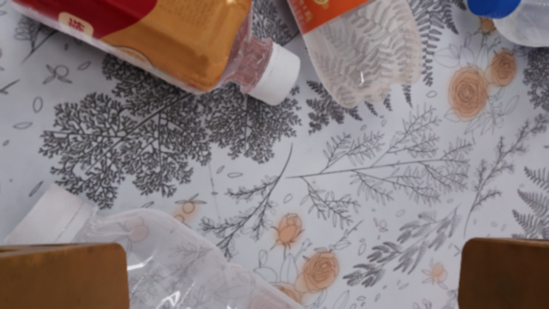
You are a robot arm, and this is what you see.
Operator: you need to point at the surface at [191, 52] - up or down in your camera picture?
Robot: up
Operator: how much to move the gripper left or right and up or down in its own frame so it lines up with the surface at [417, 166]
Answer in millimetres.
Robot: right 101, then down 32
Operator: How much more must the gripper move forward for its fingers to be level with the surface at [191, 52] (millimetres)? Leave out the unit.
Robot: 108
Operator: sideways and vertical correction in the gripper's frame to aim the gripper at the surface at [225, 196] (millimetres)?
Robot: left 34, then down 37
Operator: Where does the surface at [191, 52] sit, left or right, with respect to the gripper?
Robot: left
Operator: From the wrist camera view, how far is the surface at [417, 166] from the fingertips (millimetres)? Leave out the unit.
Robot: 239
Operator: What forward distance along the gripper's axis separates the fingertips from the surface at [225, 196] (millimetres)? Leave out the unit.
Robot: 159
